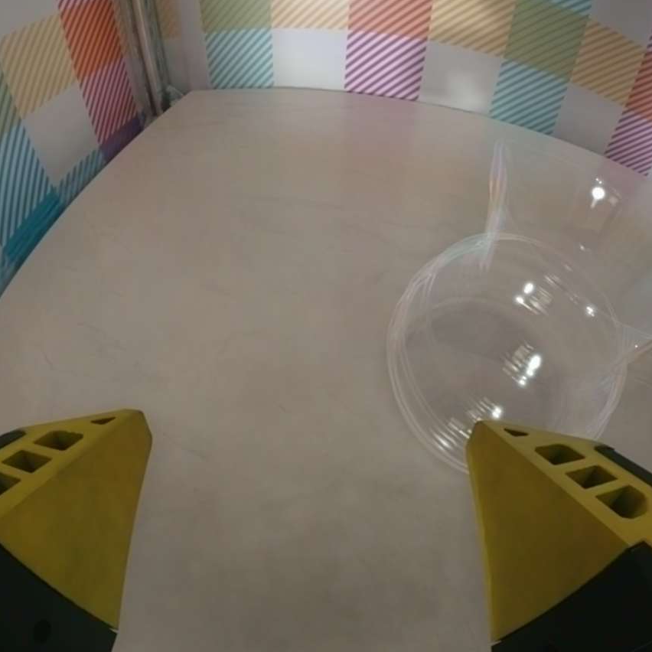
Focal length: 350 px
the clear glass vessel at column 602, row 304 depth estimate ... 12.4 centimetres
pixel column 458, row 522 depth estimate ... 12.3 centimetres
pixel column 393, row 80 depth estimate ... 33.4 centimetres
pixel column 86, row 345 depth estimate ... 16.2 centimetres
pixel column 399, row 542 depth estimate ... 12.0 centimetres
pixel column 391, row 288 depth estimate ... 18.7 centimetres
